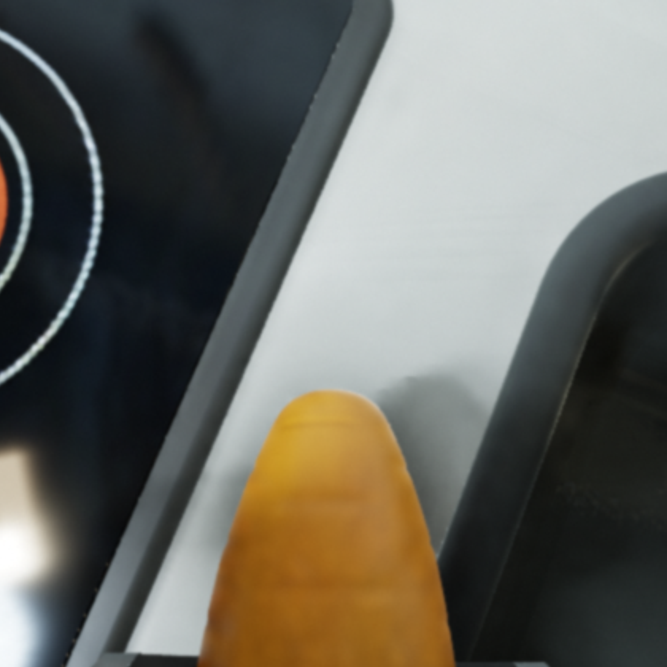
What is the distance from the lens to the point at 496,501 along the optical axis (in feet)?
0.342

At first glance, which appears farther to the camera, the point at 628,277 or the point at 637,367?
the point at 637,367

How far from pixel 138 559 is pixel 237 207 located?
7.5 cm

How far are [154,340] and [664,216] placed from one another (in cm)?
10.9

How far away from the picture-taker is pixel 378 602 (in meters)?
0.063

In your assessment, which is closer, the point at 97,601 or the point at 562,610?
the point at 97,601

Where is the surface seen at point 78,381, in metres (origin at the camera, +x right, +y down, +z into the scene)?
(-0.052, 0.010, 0.113)

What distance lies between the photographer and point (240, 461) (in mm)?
113

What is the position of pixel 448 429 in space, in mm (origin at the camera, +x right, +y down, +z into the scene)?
(24, 20, 112)

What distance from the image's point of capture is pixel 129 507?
107mm

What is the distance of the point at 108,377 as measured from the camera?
0.371ft

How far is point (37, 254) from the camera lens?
119mm

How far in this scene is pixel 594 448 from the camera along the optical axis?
0.169 meters

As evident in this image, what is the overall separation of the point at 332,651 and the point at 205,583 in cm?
5.7

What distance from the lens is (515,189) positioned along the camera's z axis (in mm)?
122

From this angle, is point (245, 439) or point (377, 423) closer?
point (377, 423)

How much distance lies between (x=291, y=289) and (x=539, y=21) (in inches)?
3.27
